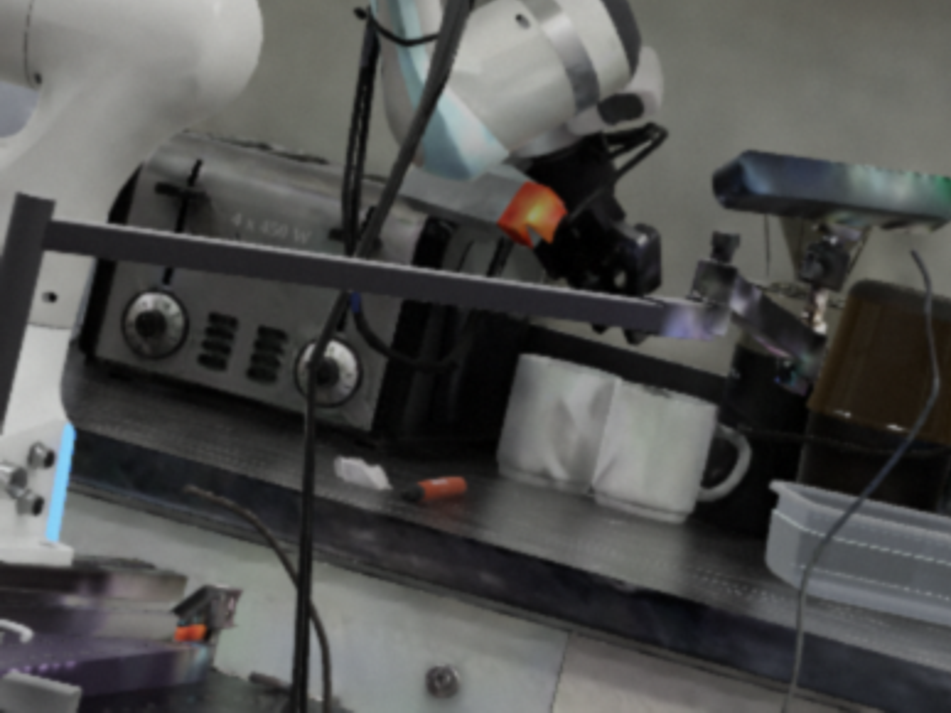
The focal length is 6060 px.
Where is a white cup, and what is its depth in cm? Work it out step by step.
Position in the image: (664, 480)
Opposite edges: (602, 441), (744, 474)
Span in the image = √((744 - 602)² + (474 - 441)²) = 146 px
Physical span ≈ 10.9 cm
Distance from the camera = focal length · physical span / span in the image = 6060 · 10.9 / 146 = 452.4 cm
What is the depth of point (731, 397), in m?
4.50
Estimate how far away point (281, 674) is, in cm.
405.2
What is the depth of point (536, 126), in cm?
411.7
